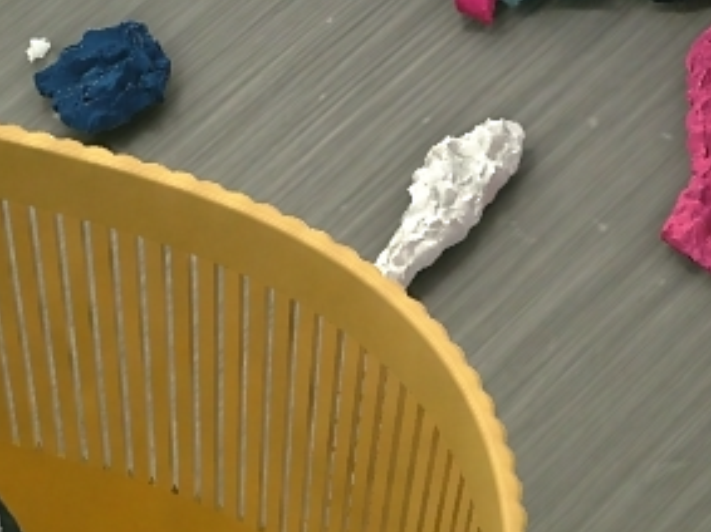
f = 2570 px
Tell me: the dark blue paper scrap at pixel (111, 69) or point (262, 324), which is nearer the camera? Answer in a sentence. In this photo, of the dark blue paper scrap at pixel (111, 69) and point (262, 324), the one closer to the camera is point (262, 324).
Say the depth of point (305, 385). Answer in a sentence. Point (305, 385) sits 48.7 cm from the camera.
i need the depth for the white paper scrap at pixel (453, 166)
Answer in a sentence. The image puts the white paper scrap at pixel (453, 166) at a depth of 82.0 cm.
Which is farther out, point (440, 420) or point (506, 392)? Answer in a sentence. Checking point (440, 420) against point (506, 392), the farther from the camera turns out to be point (506, 392).
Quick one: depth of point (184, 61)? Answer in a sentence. The distance from the camera to point (184, 61) comes out to 86.7 cm.
